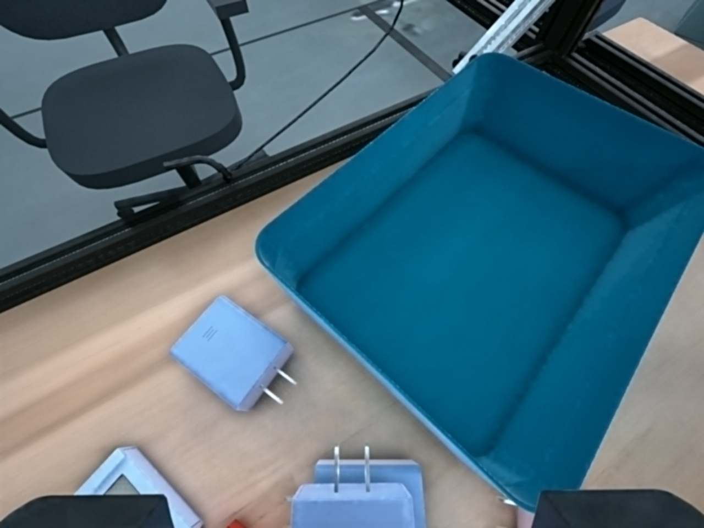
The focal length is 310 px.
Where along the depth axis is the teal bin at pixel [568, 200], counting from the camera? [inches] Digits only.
10.5
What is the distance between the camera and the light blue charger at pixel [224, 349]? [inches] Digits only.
7.2
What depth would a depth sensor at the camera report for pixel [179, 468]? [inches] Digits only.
7.1
